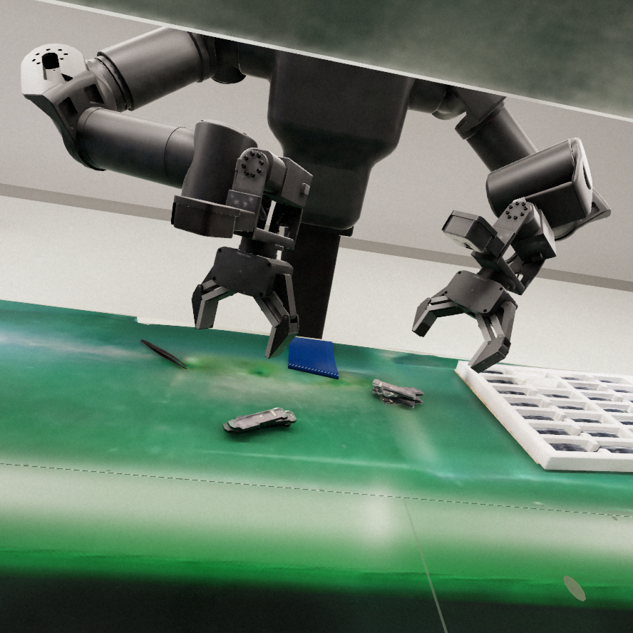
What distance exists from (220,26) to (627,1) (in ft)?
0.693

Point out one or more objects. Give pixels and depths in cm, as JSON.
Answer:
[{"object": "blue sheet", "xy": [311, 358], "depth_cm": 69.7}, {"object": "metal brackets", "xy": [276, 413], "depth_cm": 49.5}, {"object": "white tray", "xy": [559, 404], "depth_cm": 65.6}]

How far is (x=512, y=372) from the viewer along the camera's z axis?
0.735 m

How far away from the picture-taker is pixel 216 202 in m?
0.449

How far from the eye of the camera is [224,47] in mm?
655

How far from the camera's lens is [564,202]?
50.0cm

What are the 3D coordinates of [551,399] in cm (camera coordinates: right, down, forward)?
(40.7, 14.4, 65.1)

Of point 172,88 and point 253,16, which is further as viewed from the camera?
point 172,88

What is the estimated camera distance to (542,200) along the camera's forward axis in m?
0.504

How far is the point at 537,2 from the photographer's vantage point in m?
0.144

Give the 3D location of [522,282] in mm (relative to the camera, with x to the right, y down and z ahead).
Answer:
(297, -49, 544)

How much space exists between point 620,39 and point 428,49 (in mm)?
90

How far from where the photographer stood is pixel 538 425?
575 mm

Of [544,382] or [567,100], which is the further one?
[544,382]

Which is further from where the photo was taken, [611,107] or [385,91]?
[385,91]

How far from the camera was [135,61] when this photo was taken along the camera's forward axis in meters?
0.570

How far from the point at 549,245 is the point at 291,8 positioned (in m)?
0.460

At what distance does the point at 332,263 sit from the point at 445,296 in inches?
18.91
